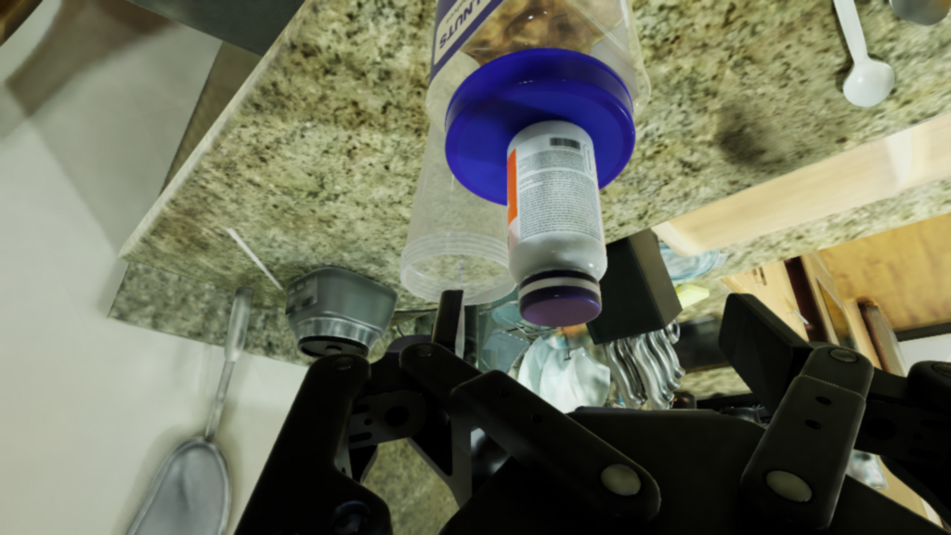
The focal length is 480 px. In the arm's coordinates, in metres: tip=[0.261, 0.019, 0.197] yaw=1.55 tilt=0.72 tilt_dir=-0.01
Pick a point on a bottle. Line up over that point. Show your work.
Bottle: pixel (543, 191)
Where the gripper would land: (559, 18)
Error right in the image ≈ -0.008 m
Error up in the image ≈ -0.033 m
Image right, in the arm's axes = (cos(yaw), sin(yaw)) = (cos(1.55), sin(1.55)) = (0.021, 1.000)
Image up, in the arm's axes = (-sin(yaw), cos(yaw)) = (-1.000, 0.021)
Move = error right * image right + error up * image up = -0.008 * (0.021, 1.000) + (-0.033) * (-1.000, 0.021) = (0.033, -0.009) m
Target = tip + move = (0.261, 0.019) + (0.033, -0.009) = (0.294, 0.010) m
Distance to move = sqrt(0.033^2 + (-0.009)^2) = 0.034 m
Lined up before moving (within 0.02 m)? 0.034 >= 0.02, so no
